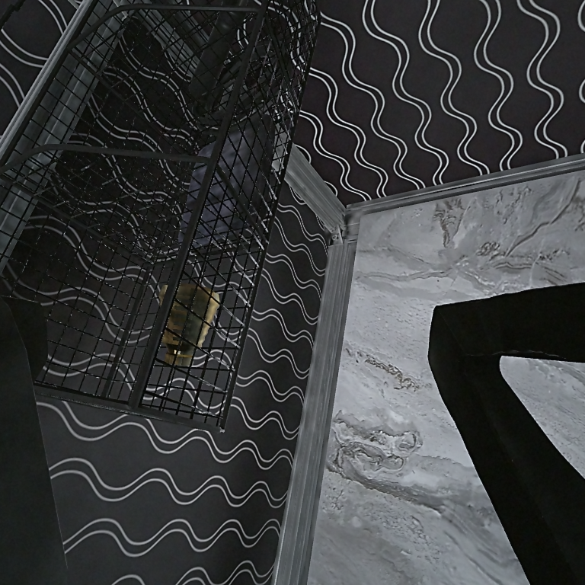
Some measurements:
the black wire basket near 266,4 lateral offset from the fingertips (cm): 0.4 to the right
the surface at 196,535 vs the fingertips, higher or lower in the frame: lower
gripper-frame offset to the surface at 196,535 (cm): 6.9 to the left, 29.8 down, 21.7 forward
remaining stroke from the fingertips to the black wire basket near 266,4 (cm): 18.1
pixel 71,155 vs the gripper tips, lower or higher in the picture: higher
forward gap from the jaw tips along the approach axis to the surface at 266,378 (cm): 35.3
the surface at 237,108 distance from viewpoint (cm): 31.9
